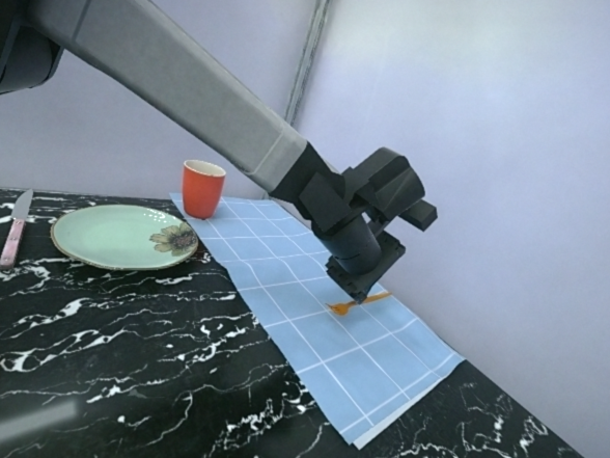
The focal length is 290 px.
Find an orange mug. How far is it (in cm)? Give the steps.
Location: (206, 192)
Endpoints: (195, 218), (206, 162)
Span in pixels = √((206 − 195)² + (218 − 162)²) = 57 px
Real span ≈ 12.4 cm
Distance from the camera = focal length × real span / span in pixels = 290 × 12.4 / 57 = 63.1 cm
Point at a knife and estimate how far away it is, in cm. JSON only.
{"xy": [11, 243], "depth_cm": 37.8}
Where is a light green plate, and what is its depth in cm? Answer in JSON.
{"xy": [118, 230], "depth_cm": 48.0}
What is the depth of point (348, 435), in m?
0.312
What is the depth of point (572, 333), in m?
0.417
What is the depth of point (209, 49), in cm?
59.6
